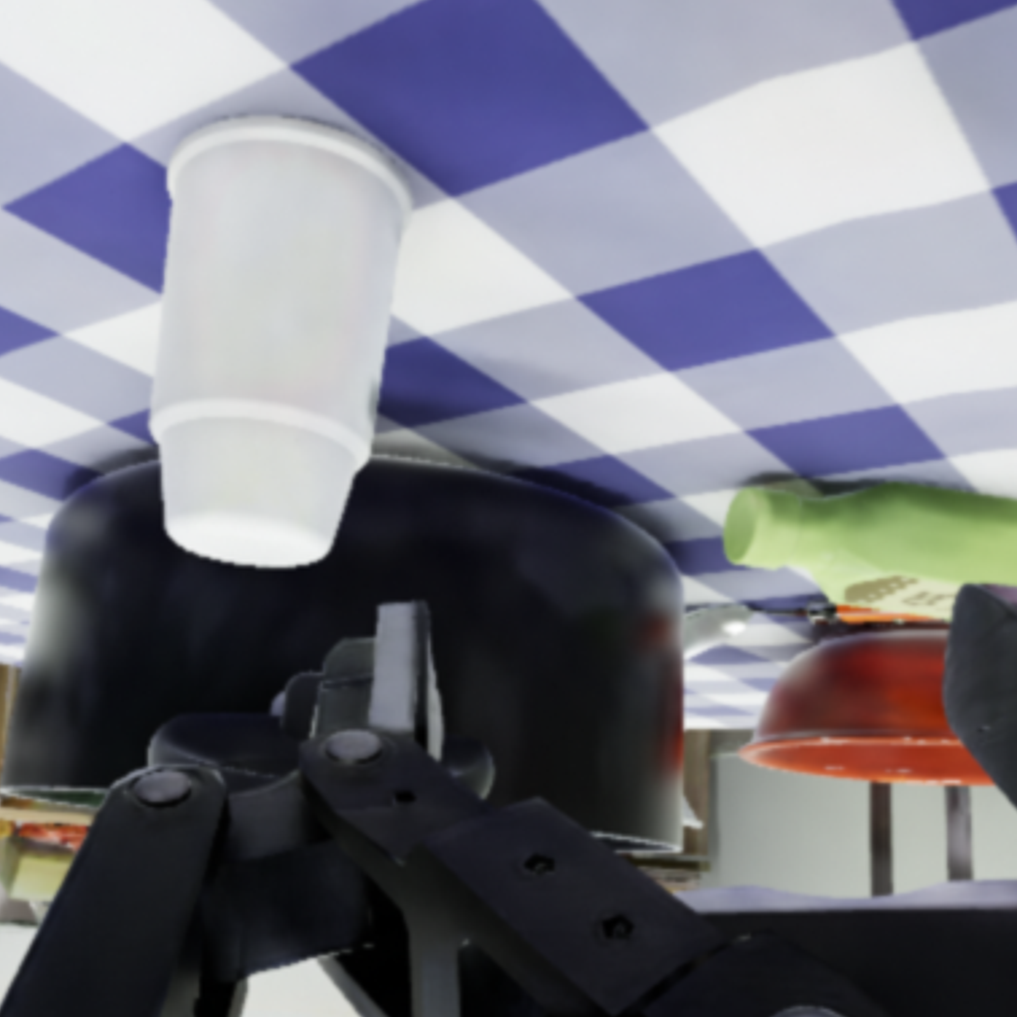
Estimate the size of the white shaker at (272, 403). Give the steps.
True size ≈ 7.6 cm
Opposite edges: (261, 564), (294, 118)
Size in pixels = sqrt((294 - 261)^2 + (564 - 118)^2) = 447 px
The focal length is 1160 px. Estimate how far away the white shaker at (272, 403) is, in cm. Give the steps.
Depth = focal length * true size / size in pixels = 1160 * 7.6 / 447 = 19.7 cm
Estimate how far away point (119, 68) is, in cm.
18.8
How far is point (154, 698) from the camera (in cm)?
32.9
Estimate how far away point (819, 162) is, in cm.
19.7
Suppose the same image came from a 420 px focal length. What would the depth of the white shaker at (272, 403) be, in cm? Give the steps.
Depth = focal length * true size / size in pixels = 420 * 7.6 / 447 = 7.1 cm
